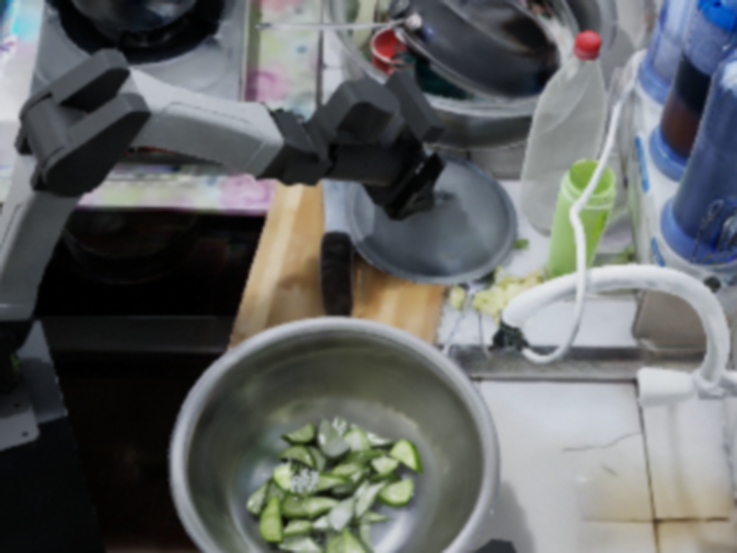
<question>The steel bowl @ (452, 433) and the water filter @ (726, 133): distance, in feet?</question>
<answer>1.4</answer>
<question>Tell me how far into the scene the steel bowl @ (452, 433) sits, measured from the camera. Use feet.</question>
<answer>4.8</answer>
<question>Can you estimate how far the clear plastic bottle @ (580, 105) is from the curved white pipe @ (673, 282), in feet?</question>
<answer>1.4</answer>
